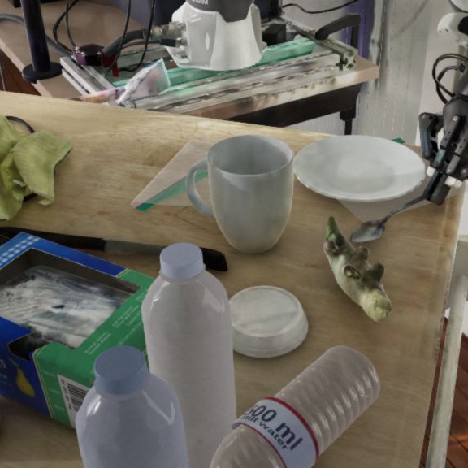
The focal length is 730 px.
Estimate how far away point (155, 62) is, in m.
1.285
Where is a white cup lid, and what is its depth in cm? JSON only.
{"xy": [270, 330], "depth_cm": 69.6}
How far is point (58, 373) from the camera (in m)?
0.579
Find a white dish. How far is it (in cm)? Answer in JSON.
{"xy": [351, 160], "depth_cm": 99.4}
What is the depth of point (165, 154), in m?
1.022
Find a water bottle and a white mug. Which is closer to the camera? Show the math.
Water bottle: at (150, 424), depth: about 41.2 cm
White mug: at (265, 184), depth: about 76.1 cm
Compare the depths: 41.2 < 76.1
Closer to the camera: water bottle
